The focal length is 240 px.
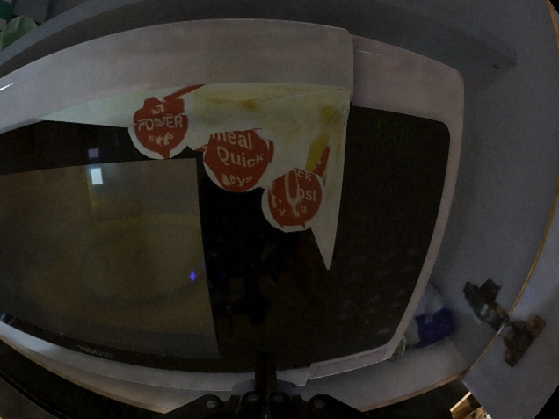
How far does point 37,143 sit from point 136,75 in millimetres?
77

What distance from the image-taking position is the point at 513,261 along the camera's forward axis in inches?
6.23

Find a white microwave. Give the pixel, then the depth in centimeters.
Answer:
(182, 261), 12.0 centimeters

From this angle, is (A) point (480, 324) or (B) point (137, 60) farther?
(A) point (480, 324)

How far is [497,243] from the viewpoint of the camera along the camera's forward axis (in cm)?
18.5

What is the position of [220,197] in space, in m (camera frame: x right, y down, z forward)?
(-0.028, -0.006, 0.111)

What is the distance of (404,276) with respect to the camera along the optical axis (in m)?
0.157

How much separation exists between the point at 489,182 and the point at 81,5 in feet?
1.384

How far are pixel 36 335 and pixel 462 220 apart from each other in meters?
0.511

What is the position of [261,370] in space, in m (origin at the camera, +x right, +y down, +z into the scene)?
(-0.009, 0.091, 0.113)

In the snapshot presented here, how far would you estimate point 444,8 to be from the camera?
10.7cm

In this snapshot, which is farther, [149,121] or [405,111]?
[405,111]

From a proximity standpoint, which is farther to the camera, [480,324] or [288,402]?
[480,324]

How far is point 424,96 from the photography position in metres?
0.112

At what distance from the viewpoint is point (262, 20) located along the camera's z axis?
0.281 ft

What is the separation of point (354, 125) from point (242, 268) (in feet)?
0.314

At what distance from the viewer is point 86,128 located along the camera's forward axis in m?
0.087

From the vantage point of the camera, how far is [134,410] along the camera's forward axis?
0.188m
